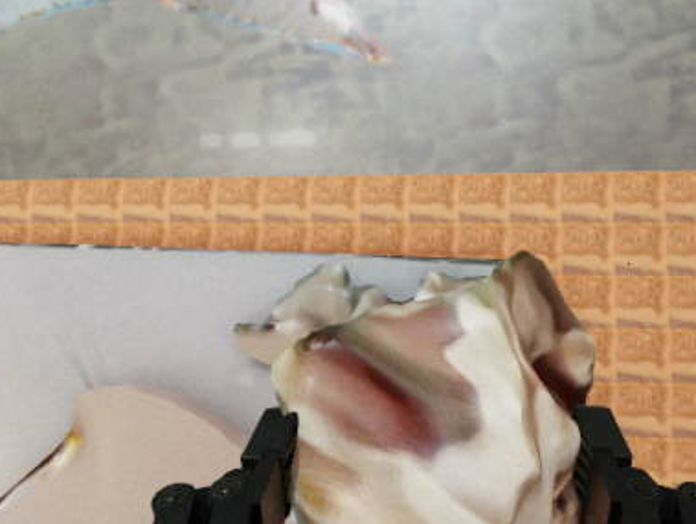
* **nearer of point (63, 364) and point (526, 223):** point (526, 223)
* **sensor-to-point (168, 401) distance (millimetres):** 223
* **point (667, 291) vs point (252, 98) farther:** point (252, 98)
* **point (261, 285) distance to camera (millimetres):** 234
